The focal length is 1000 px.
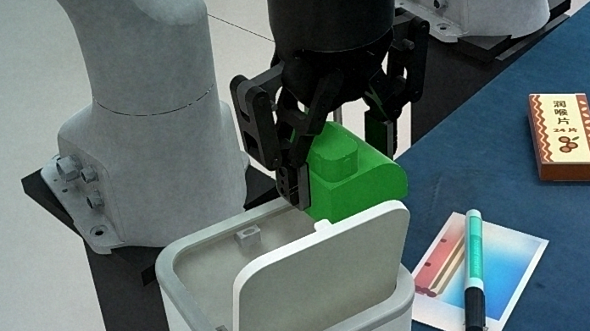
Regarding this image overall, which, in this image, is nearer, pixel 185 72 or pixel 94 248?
pixel 185 72

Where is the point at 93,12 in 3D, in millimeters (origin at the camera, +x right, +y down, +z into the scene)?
(-157, -120, 778)

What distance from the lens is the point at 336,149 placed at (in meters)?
0.62

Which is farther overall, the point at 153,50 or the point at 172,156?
the point at 172,156

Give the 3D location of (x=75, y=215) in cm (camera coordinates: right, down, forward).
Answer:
(-20.8, 4.8, 95.1)

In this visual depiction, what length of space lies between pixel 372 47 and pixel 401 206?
4.02 inches

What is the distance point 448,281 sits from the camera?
0.87 metres

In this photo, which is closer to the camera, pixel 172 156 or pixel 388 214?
pixel 388 214

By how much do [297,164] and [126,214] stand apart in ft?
1.06

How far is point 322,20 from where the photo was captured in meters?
0.55

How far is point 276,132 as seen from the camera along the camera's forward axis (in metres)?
0.59

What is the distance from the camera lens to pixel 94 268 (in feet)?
3.33

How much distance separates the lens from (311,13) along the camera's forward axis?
0.55 metres

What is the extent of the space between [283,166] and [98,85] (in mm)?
285

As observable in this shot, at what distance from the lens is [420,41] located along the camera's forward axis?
2.066 ft

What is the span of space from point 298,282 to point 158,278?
127 millimetres

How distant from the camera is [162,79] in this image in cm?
82.4

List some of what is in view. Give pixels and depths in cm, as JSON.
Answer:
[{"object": "teal marker", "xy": [475, 234], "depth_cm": 89.1}]
